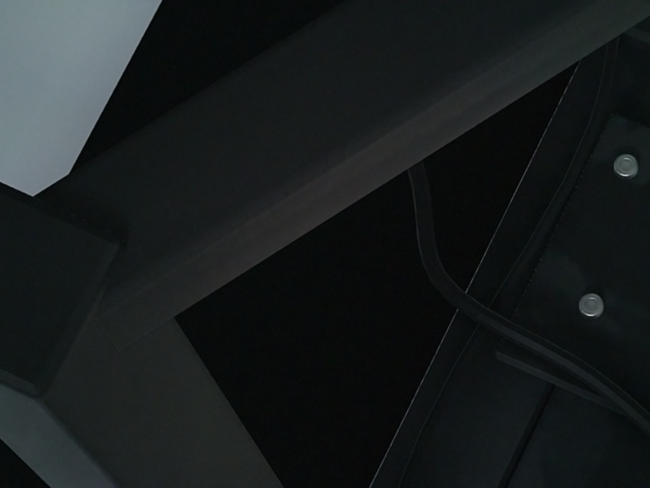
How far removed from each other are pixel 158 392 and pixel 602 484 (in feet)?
1.404

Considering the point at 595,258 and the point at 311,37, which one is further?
the point at 595,258

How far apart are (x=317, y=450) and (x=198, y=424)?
0.737m

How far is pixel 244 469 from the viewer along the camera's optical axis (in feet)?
1.816

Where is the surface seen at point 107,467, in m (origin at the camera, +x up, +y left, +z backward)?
(-0.039, 0.038, -0.465)

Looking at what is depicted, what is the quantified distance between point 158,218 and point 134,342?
3.1 cm

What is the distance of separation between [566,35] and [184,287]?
0.075 m

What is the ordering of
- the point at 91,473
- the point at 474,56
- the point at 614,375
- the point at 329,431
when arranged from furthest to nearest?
the point at 329,431 > the point at 614,375 > the point at 91,473 > the point at 474,56

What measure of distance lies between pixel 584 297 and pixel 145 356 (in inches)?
17.61

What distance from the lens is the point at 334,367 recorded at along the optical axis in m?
1.253

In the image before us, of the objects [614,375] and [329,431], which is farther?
[329,431]

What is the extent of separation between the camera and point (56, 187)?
1.413 ft

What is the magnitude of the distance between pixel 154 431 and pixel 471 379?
0.423 metres

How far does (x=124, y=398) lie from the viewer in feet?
1.497

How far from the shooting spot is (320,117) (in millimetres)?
428

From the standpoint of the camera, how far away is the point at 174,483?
50.9cm

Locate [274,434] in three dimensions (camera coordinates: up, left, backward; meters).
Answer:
(-0.090, 0.024, -1.247)

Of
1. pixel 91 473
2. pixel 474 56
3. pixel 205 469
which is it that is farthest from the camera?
pixel 205 469

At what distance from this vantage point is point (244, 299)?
4.164 ft

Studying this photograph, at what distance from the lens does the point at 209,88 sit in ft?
1.421

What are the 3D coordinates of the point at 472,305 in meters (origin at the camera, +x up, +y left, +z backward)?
(-0.021, -0.049, -0.879)

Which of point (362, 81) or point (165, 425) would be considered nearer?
point (362, 81)

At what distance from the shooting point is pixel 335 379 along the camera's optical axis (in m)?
1.251
